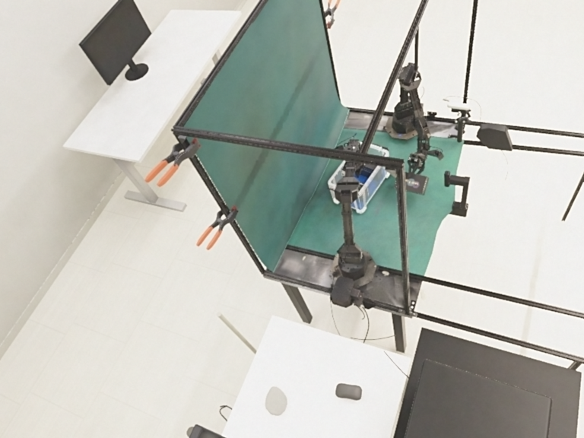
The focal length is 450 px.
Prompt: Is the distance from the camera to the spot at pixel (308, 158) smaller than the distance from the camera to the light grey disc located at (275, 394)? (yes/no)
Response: No.

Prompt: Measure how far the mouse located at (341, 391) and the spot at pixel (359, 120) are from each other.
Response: 1.55 metres.

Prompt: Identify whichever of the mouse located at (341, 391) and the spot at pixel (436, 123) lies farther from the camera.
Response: The spot at pixel (436, 123).

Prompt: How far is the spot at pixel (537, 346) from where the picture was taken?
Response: 1.76 metres.

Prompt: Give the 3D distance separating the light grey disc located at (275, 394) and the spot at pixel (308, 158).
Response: 1.20 metres.

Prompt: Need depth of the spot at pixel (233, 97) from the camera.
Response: 1.67 metres.

